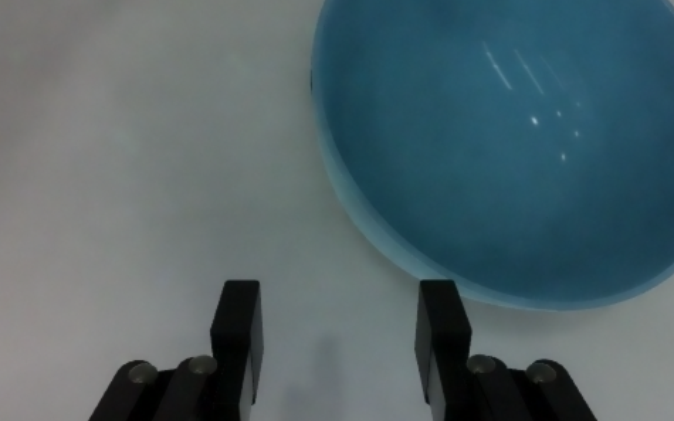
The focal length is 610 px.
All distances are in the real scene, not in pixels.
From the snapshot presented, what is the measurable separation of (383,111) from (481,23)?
59 millimetres

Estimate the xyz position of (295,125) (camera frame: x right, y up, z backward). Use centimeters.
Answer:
(-1.8, 3.7, -26.7)

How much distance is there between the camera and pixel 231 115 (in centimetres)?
26.2

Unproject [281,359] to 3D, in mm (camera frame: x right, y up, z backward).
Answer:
(-21, -57, -236)

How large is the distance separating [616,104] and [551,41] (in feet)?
0.127

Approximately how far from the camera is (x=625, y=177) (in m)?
0.251

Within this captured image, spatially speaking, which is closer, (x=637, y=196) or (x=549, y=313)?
(x=637, y=196)

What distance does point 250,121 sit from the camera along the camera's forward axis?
263 mm

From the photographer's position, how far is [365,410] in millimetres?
237

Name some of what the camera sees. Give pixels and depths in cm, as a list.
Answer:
- blue bowl (450, 87): 27.9 cm

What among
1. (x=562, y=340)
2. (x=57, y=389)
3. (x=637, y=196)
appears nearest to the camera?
(x=57, y=389)

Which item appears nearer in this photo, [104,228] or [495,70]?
[104,228]

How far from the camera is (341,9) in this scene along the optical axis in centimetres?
21.7

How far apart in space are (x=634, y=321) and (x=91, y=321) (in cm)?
22.7

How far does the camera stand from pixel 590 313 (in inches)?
10.55

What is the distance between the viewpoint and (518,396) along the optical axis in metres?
0.102

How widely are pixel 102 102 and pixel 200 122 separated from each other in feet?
0.134

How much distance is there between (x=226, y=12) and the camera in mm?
277
